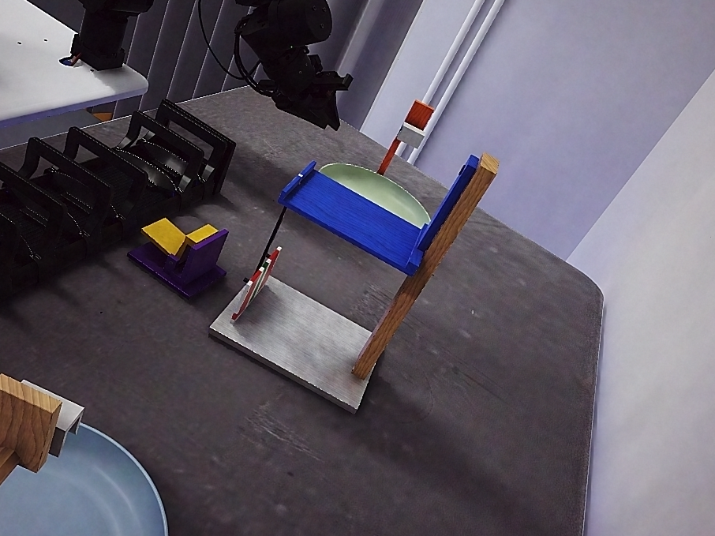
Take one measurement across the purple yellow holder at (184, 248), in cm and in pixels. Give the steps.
Physical size ≈ 9.8 cm
Edge pixels: (150, 224), (224, 277)
Size in pixels = √((224 - 150)² + (277 - 224)²) = 91 px
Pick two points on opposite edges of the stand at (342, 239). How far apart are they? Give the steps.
Physical size ≈ 16.0 cm
Edge pixels: (277, 201), (423, 287)
Size in pixels = √((423 - 277)² + (287 - 201)²) = 169 px
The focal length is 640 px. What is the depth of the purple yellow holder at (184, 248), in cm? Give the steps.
Depth = focal length × physical size / size in pixels = 640 × 9.8 / 91 = 68.9 cm
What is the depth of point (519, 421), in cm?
76.0
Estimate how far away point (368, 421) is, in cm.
64.9
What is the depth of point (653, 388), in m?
0.746
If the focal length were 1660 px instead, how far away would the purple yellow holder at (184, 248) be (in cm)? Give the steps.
Depth = focal length × physical size / size in pixels = 1660 × 9.8 / 91 = 178.8 cm
